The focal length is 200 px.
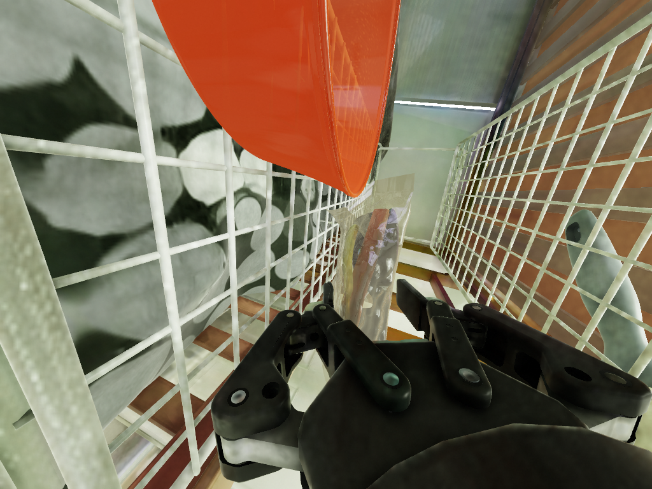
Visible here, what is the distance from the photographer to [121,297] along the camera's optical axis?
15.8 cm

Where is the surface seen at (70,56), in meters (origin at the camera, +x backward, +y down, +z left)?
(-0.119, -0.113, 0.155)

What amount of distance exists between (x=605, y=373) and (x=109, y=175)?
291 mm

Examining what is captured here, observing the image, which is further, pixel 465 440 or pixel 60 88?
pixel 60 88

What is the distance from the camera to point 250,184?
299 millimetres

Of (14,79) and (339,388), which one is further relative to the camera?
(14,79)

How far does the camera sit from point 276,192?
0.385 m

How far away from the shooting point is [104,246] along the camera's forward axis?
0.508 ft

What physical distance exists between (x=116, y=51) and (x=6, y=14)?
4.2 centimetres

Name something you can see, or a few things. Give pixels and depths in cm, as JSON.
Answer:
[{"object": "white wire shelf rack", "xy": [34, 379], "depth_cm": 2.9}]

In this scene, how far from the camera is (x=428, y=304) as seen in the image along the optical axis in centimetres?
11.6

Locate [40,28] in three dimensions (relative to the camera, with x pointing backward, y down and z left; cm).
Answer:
(-10.8, -11.8, 15.7)

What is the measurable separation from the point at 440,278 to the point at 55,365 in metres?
1.108

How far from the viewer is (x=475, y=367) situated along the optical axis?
6.6cm

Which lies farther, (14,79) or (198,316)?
(198,316)

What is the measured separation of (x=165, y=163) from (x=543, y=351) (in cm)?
14.9

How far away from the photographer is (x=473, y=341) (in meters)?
0.108

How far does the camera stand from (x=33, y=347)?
0.091ft
